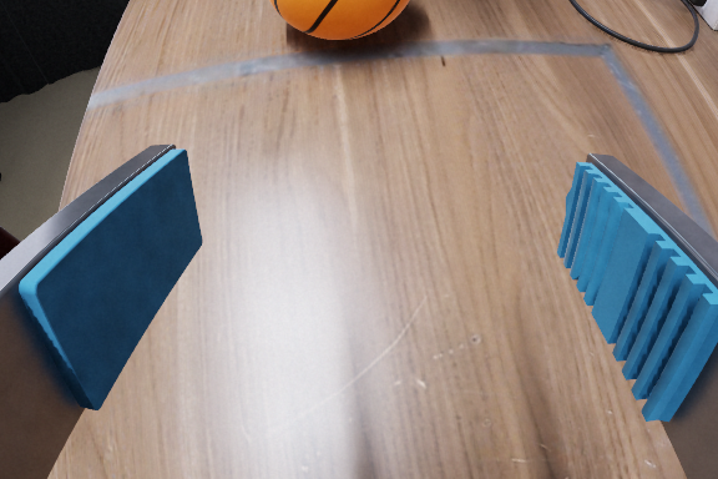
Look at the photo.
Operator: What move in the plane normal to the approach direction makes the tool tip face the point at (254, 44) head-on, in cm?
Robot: 11.2 cm left, 1.2 cm up
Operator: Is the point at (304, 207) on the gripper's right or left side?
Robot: Left
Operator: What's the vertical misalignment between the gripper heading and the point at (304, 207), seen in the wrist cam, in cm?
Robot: 8.0 cm down
